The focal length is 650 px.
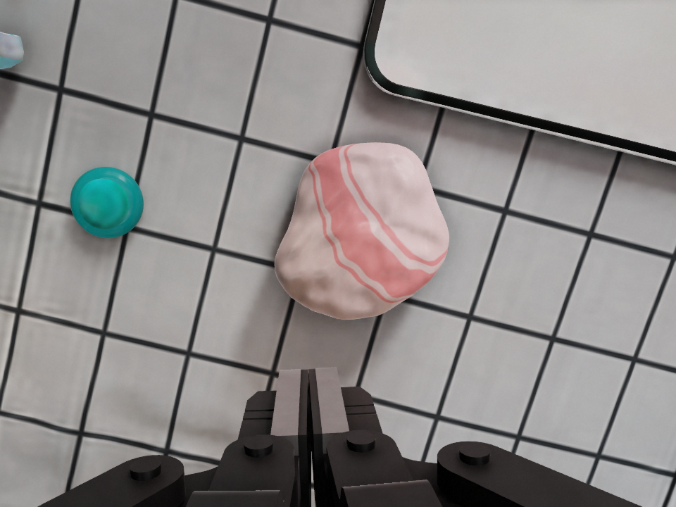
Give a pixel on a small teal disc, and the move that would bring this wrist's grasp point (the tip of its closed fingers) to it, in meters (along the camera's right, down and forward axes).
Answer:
(95,203), offset (-0.091, -0.058, 0.109)

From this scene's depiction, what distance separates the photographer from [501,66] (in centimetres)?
26.1

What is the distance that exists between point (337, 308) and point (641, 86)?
150 millimetres

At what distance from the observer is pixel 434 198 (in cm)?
26.1

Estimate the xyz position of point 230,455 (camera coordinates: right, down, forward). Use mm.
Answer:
(-18, 34, 110)

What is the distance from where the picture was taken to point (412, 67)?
259 mm

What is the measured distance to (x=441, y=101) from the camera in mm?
262

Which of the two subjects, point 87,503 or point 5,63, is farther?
point 5,63

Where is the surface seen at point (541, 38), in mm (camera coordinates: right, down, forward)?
(80, -85, 260)

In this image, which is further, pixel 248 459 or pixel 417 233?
pixel 417 233

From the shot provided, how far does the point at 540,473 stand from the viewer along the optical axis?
0.102 metres

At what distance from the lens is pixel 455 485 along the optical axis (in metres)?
0.103

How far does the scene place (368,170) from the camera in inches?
9.97

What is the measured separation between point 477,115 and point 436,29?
3.8cm

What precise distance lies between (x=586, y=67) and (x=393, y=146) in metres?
0.083

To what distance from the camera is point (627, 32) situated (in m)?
0.261

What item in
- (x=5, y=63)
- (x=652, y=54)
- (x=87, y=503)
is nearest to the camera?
(x=87, y=503)

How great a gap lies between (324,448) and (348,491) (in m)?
0.031
